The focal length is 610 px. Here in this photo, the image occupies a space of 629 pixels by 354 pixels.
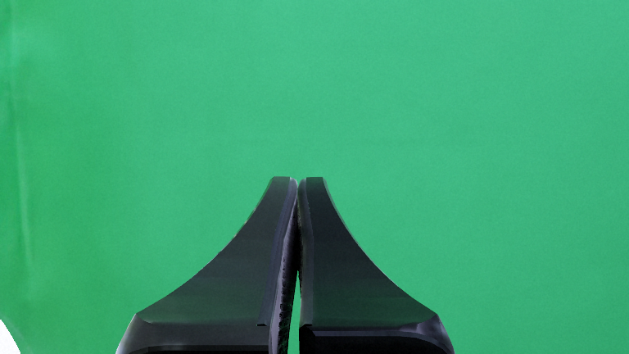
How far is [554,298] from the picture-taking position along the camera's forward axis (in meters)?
0.54

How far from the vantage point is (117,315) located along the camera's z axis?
53.8 centimetres

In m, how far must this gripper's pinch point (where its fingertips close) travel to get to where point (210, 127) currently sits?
0.39

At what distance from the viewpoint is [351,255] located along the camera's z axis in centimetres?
11.8

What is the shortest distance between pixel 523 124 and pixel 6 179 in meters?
0.46

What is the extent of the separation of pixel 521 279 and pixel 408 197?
0.12 meters

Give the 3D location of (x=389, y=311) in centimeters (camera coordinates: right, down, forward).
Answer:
(1.2, 2.1, 9.6)

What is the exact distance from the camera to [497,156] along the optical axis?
0.54 m

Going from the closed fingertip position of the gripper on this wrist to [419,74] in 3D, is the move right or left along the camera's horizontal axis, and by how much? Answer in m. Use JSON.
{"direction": "right", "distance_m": 0.096}

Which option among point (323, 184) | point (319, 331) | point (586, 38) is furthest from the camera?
point (586, 38)

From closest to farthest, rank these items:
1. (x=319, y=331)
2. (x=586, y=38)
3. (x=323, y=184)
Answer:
1. (x=319, y=331)
2. (x=323, y=184)
3. (x=586, y=38)

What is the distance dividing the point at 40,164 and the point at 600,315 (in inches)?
20.00

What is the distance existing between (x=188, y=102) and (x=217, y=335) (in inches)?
18.37

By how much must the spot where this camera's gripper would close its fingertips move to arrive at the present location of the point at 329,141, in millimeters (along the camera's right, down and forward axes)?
(18, -40, 375)

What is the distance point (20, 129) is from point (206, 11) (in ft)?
0.64

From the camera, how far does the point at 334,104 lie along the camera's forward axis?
53.6 centimetres

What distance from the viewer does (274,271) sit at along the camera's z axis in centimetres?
11.2

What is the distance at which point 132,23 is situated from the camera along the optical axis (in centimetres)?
53.5

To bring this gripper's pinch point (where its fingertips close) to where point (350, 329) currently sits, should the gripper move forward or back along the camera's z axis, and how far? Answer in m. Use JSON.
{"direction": "back", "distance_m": 0.073}

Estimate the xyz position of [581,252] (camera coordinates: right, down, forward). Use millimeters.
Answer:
(233, 66, 536)

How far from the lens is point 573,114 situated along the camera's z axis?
535mm

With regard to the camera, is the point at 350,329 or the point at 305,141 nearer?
the point at 350,329

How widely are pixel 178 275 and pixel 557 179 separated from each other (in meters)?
0.34

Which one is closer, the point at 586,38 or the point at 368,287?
the point at 368,287

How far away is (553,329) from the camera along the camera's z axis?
536 mm

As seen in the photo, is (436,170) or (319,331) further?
(436,170)

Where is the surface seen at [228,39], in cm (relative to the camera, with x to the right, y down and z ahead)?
(-7.5, -12.0, 53.5)
